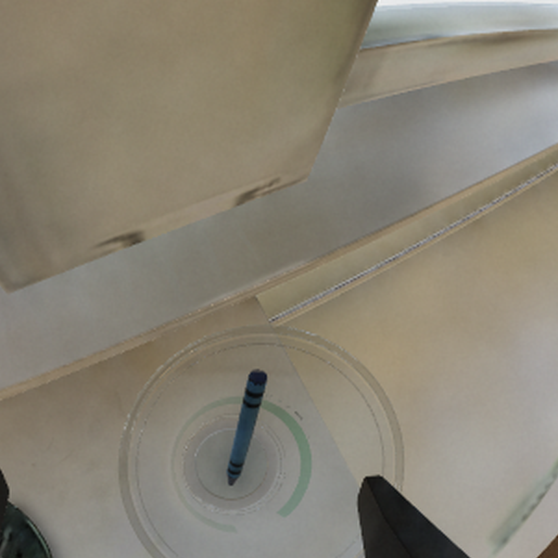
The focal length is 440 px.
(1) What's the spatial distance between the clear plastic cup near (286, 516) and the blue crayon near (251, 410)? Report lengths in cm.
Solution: 5.7
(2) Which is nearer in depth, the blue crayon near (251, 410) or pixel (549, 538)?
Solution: blue crayon near (251, 410)
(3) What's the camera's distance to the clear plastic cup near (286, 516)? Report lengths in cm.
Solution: 18.5
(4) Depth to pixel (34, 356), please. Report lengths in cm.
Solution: 16.5
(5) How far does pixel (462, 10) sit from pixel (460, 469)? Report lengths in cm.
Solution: 46.9
